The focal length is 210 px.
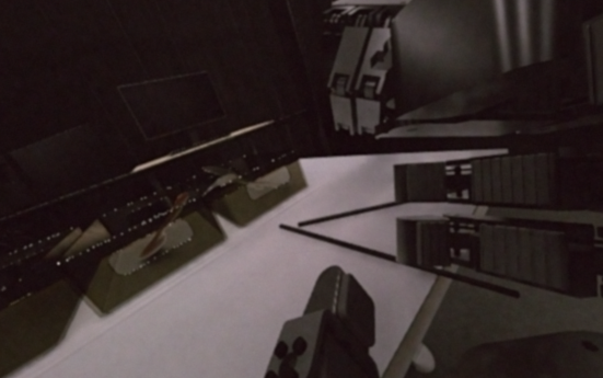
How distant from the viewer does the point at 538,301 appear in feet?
2.009

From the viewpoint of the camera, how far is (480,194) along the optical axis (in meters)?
0.095

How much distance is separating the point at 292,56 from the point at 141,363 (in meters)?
1.447

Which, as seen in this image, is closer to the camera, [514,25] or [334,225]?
[514,25]

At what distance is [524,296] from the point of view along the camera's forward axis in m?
0.639

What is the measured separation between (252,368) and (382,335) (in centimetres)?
8.5

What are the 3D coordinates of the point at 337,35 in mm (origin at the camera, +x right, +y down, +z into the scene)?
(39, -156, 204)

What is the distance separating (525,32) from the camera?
2.5 centimetres

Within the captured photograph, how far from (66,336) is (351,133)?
0.382 meters

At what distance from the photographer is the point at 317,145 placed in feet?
4.914

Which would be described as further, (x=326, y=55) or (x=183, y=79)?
(x=183, y=79)

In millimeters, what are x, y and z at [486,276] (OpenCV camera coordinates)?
(691, 321, 738)

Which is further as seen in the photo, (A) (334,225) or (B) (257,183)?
(B) (257,183)

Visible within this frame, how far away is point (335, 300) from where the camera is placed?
0.241ft

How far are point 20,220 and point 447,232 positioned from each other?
49.85 inches

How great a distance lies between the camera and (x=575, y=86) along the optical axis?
0.050 metres

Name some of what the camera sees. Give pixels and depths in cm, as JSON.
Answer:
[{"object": "black chopstick", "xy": [355, 247], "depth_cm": 20.0}, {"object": "translucent basket", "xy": [92, 275], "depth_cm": 24.5}]

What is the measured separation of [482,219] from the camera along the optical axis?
91 millimetres
